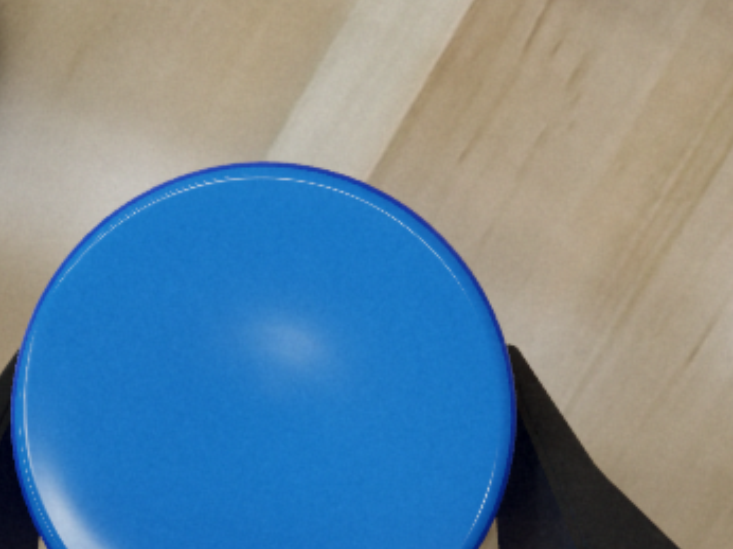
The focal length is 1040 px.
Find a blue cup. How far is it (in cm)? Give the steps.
Position in the image: (272, 335)
Edge pixels: (10, 415), (516, 415)
Size in the image = 516 - 10 = 506 px
Physical size ~ 6.2 cm
Depth = focal length * physical size / size in the image = 1040 * 6.2 / 506 = 12.7 cm
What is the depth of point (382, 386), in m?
0.127
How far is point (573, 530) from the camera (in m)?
0.118
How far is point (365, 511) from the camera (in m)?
0.125
